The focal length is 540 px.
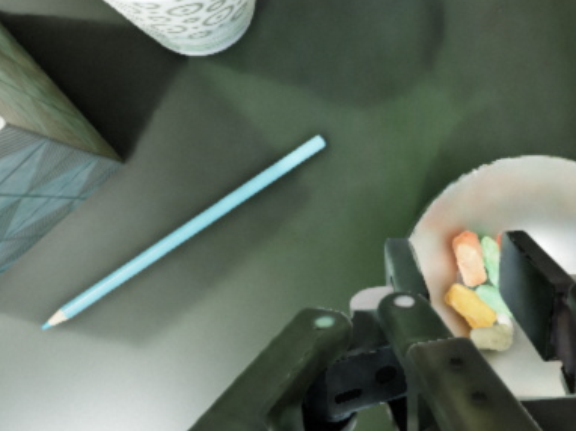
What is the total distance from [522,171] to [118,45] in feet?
0.70

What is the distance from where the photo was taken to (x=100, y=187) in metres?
0.29

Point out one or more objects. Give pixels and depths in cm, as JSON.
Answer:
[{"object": "light orange gummy sweet", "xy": [475, 270], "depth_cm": 28.1}, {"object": "blue pencil", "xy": [145, 259], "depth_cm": 28.0}, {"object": "yellow-orange gummy sweet", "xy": [478, 308], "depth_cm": 27.8}, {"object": "pale gummy sweet", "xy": [484, 335], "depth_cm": 27.3}]

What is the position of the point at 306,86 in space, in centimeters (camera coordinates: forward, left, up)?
(28.7, -1.0, 6.9)

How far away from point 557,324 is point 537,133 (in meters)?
0.19

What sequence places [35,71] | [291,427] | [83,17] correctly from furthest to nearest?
[83,17] → [35,71] → [291,427]

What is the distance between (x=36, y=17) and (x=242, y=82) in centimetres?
11.0

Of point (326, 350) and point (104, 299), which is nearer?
point (326, 350)

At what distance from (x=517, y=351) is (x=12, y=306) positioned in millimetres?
264

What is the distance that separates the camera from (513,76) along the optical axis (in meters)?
0.29

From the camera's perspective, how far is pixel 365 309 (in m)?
0.13

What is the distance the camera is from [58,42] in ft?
0.94

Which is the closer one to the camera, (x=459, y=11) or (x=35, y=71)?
(x=35, y=71)

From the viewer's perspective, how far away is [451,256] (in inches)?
11.24

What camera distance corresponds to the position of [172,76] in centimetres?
28.6

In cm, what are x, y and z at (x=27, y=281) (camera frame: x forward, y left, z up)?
(28.6, 13.5, -3.4)

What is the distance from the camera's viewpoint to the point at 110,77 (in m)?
0.29

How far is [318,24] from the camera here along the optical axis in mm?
287
